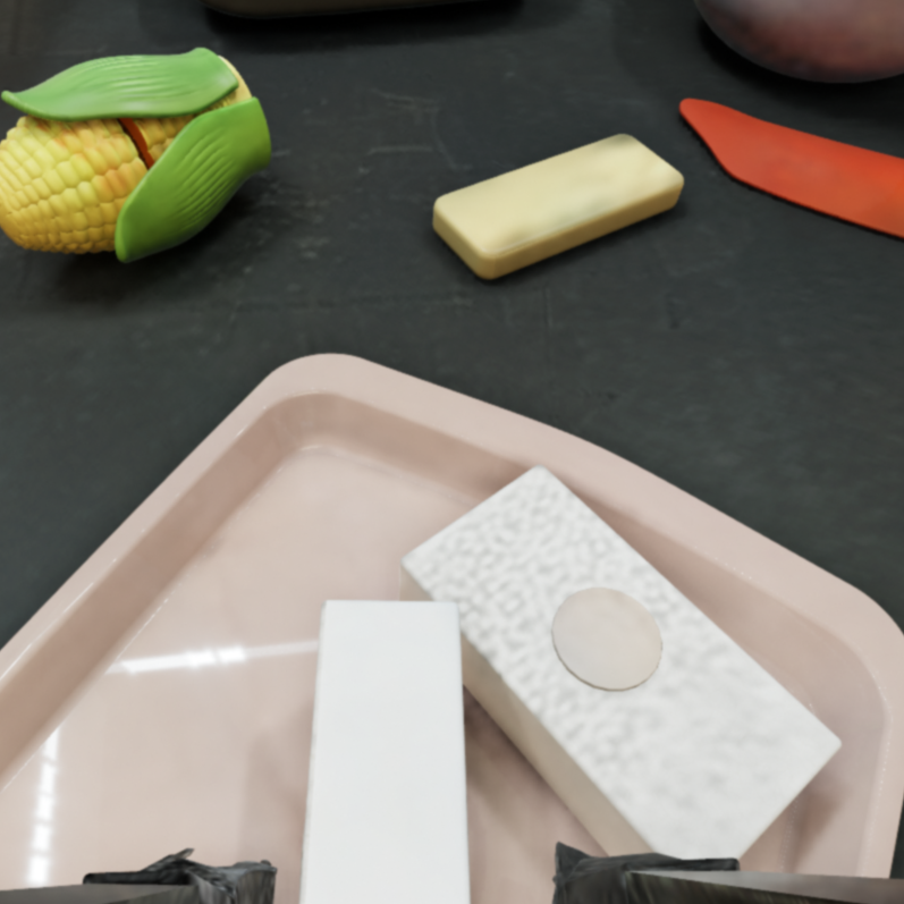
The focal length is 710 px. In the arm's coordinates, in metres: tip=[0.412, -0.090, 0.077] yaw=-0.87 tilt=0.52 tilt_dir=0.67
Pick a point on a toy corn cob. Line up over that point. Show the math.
Toy corn cob: at (175, 84)
Where the gripper would land: (405, 895)
Offset right in the picture ≈ -0.060 m
Offset up in the picture ≈ 0.182 m
Picture right, in the arm's axes = (cos(yaw), sin(yaw)) = (cos(-0.87), sin(-0.87)) = (0.645, -0.764)
Picture up, in the arm's axes = (-sin(yaw), cos(yaw)) = (0.764, 0.645)
Move = offset right * picture right + offset up * picture up = -0.060 * (0.645, -0.764) + 0.182 * (0.764, 0.645) = (0.100, 0.163) m
Goal = tip + move = (0.412, -0.090) + (0.100, 0.163) = (0.512, 0.073) m
Length of the move = sqrt(0.100^2 + 0.163^2) = 0.191 m
Lined up to begin with (within 0.02 m)? 0.191 >= 0.02, so no
